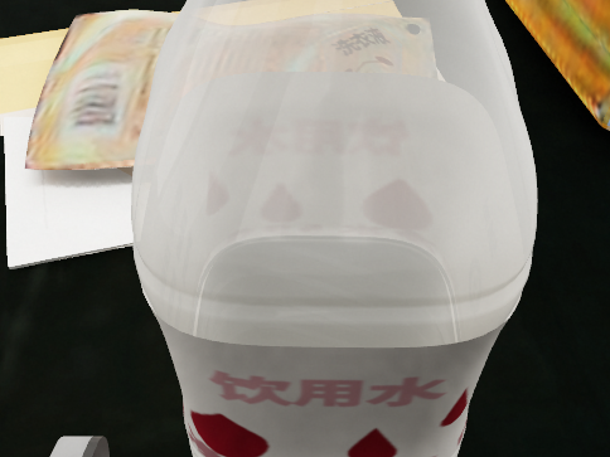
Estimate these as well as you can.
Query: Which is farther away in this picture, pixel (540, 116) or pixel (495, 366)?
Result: pixel (540, 116)
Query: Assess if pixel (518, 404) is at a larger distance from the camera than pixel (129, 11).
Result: no
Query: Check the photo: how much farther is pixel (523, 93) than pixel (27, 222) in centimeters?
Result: 5.8
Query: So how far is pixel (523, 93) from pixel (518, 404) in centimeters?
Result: 17.5
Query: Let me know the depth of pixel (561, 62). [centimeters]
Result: 37.6
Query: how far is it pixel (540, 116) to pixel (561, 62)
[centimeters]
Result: 3.4
